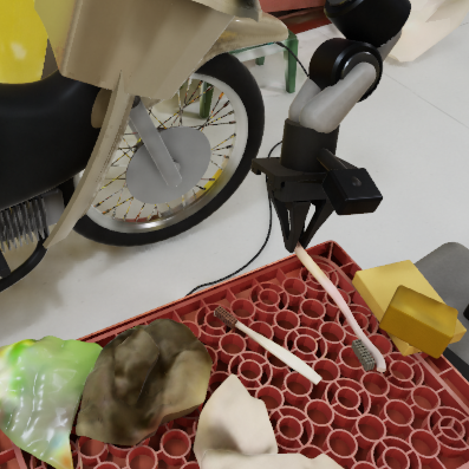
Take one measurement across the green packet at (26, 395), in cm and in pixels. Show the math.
Physical size ~ 10.4 cm
Opposite edges: (15, 444), (40, 339)
Size in pixels = sqrt((40 - 15)**2 + (444 - 339)**2) = 108 px
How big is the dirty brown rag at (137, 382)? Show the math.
Physical size ~ 13.8 cm
Opposite edges: (77, 419), (203, 344)
Size in pixels = sqrt((203 - 77)**2 + (419 - 344)**2) = 147 px
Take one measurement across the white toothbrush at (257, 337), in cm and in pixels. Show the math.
Physical size ~ 13.3 cm
Opposite edges: (215, 309), (320, 380)
Size in pixels = sqrt((320 - 215)**2 + (380 - 309)**2) = 127 px
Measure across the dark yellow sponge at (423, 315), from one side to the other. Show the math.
Physical size ~ 5.3 cm
Opposite edges: (409, 343), (432, 298)
Size in pixels = sqrt((432 - 409)**2 + (343 - 298)**2) = 51 px
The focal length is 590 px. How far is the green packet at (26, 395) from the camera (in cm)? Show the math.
Distance from the camera = focal length * physical size / size in pixels = 590 * 10.4 / 108 = 56.8 cm
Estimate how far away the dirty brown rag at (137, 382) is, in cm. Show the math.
Distance from the camera = focal length * physical size / size in pixels = 590 * 13.8 / 147 = 55.4 cm
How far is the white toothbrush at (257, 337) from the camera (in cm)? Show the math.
Distance from the camera = focal length * physical size / size in pixels = 590 * 13.3 / 127 = 61.8 cm
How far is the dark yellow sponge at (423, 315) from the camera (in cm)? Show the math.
Distance from the camera = focal length * physical size / size in pixels = 590 * 5.3 / 51 = 61.3 cm
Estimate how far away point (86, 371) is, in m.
0.589
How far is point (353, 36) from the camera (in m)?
0.570
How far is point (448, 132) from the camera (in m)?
1.960
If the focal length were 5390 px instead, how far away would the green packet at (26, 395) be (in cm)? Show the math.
Distance from the camera = focal length * physical size / size in pixels = 5390 * 10.4 / 108 = 519.0 cm
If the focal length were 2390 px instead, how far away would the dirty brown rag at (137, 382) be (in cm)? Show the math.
Distance from the camera = focal length * physical size / size in pixels = 2390 * 13.8 / 147 = 224.4 cm
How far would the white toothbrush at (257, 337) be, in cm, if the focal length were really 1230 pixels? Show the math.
Distance from the camera = focal length * physical size / size in pixels = 1230 * 13.3 / 127 = 128.8 cm
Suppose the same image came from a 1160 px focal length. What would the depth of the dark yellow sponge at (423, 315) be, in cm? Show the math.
Distance from the camera = focal length * physical size / size in pixels = 1160 * 5.3 / 51 = 120.5 cm
